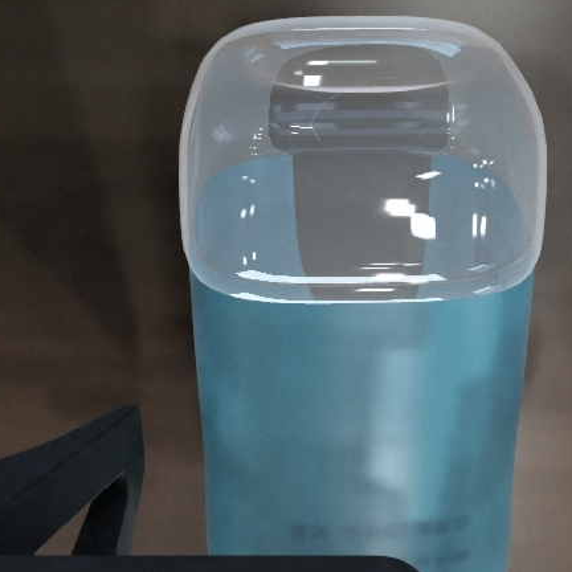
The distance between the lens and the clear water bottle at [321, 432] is 0.141m.
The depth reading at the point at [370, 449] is 0.143m.
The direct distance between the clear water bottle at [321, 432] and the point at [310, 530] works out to 0.019m.
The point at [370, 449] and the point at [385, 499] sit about 0.010m from each other.
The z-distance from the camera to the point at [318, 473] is 0.145m.
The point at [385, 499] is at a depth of 0.148m.
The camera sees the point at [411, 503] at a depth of 0.148m.
